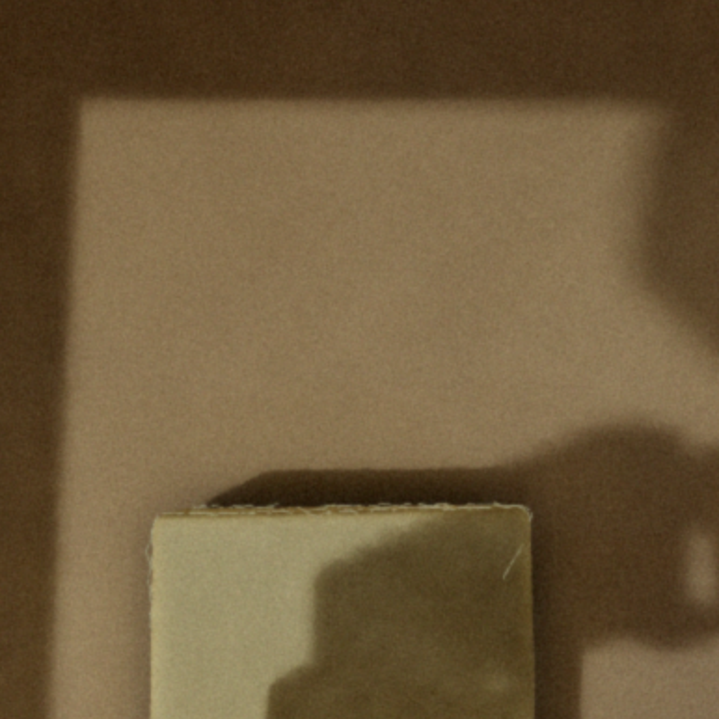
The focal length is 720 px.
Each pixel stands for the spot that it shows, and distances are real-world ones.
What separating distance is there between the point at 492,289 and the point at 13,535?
0.370 ft

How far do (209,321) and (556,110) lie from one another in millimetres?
90

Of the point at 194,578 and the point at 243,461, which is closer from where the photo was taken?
the point at 194,578

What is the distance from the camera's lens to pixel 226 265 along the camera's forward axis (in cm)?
15.7

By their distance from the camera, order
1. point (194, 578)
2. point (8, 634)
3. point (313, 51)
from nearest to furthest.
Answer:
point (194, 578) → point (8, 634) → point (313, 51)

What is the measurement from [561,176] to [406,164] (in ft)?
0.113

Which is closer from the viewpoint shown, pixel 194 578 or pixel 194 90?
pixel 194 578

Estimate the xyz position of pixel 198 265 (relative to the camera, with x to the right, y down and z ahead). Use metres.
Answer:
(-0.035, -0.020, 0.157)

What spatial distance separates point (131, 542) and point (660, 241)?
0.130 meters

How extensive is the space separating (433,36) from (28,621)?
0.503ft

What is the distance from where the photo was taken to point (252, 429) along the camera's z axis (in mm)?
152

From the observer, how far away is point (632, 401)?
0.506ft

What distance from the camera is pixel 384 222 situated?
0.524ft

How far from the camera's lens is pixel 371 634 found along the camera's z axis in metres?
0.123

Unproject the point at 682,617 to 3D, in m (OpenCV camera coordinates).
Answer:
(0.067, 0.053, 0.147)

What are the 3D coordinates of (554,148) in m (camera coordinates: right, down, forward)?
(0.043, -0.047, 0.163)

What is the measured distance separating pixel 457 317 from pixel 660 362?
0.045 m

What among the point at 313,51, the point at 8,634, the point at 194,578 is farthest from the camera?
the point at 313,51

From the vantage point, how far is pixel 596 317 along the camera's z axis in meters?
0.157

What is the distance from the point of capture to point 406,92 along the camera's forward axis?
0.165 meters

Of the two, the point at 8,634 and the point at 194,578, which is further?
the point at 8,634

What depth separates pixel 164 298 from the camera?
0.156 meters

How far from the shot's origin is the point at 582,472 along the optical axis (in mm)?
152
